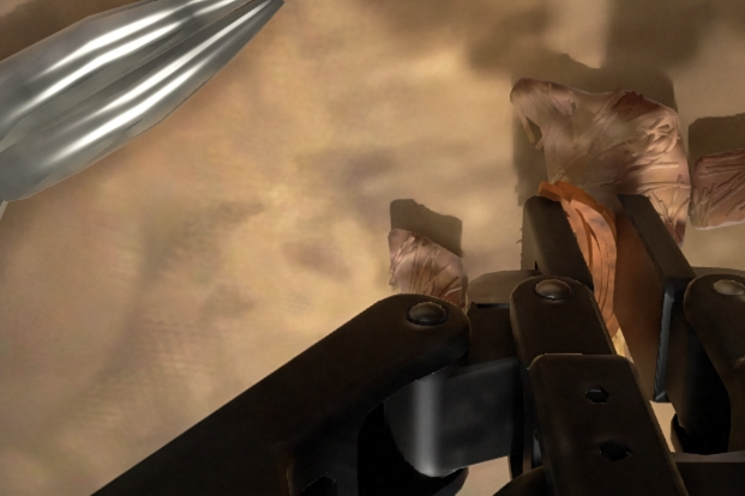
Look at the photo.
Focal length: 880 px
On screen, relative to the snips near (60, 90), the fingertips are lower.
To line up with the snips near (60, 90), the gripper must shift left.
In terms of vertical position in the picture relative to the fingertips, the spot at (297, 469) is further down.
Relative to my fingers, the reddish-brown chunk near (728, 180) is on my right.
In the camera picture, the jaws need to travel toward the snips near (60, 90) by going up.
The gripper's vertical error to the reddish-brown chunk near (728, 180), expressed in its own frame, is 0.8 centimetres up.
